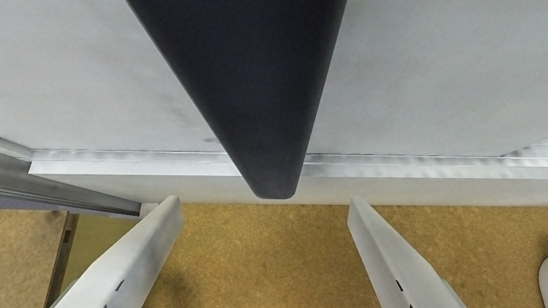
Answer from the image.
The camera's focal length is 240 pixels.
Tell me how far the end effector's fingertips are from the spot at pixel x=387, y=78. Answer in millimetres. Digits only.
99
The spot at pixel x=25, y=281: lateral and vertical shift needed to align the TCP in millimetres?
250 to the left; 147 down
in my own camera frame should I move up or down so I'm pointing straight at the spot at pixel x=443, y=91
up
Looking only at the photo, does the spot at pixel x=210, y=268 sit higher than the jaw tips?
no
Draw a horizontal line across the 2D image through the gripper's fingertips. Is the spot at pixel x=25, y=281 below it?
yes
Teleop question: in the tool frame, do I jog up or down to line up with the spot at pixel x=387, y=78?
up
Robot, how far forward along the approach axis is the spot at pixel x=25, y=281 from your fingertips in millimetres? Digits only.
81
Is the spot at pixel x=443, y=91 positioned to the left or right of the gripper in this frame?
right
